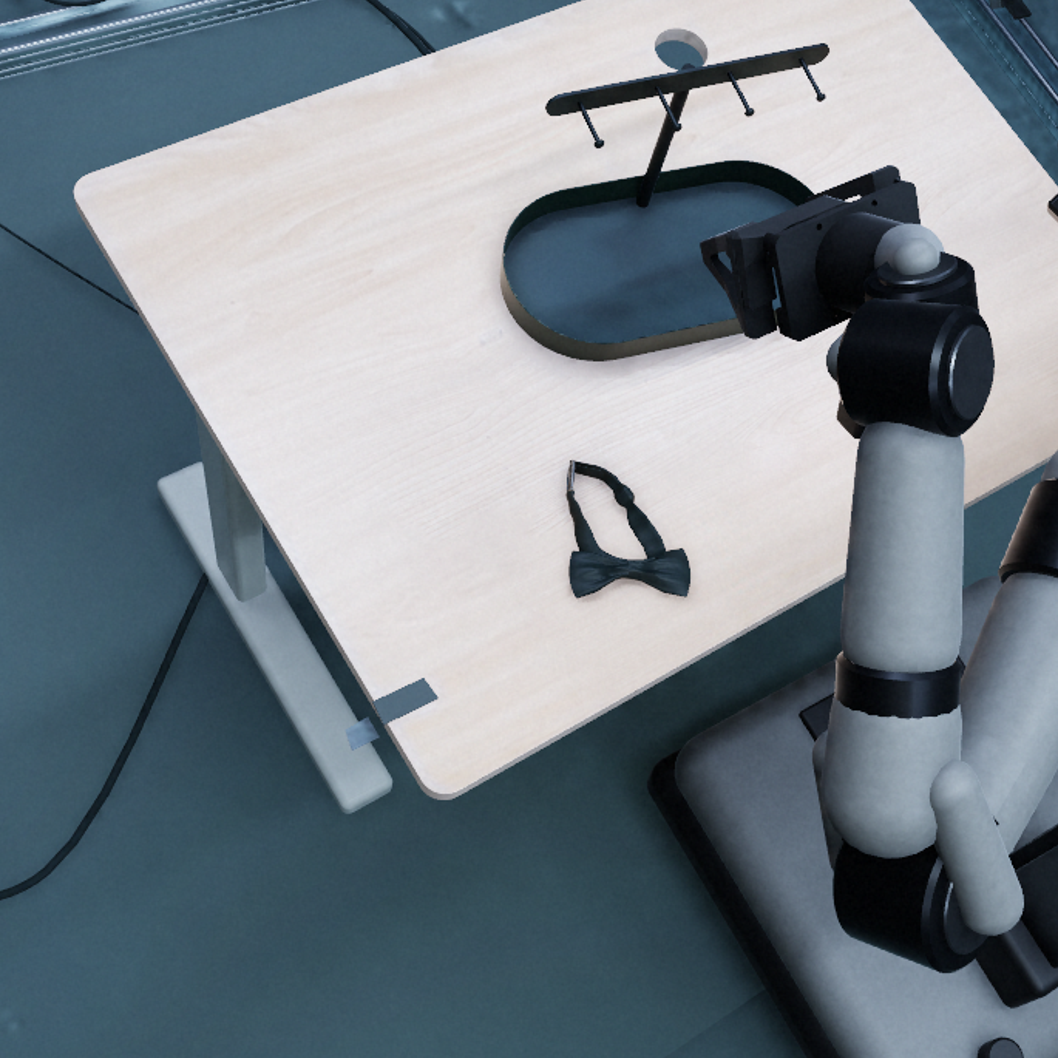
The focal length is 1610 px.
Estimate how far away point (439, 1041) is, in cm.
169.3
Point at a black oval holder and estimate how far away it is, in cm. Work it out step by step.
Location: (637, 295)
Edge pixels: (506, 233), (807, 187)
Apparent size = √((807 − 506)² + (233 − 187)²) = 304 px
Actual size ≈ 27.4 cm
Distance = focal length × actual size / apparent size = 1610 × 27.4 / 304 = 145.1 cm
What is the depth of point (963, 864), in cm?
82.4
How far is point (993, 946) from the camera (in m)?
1.596
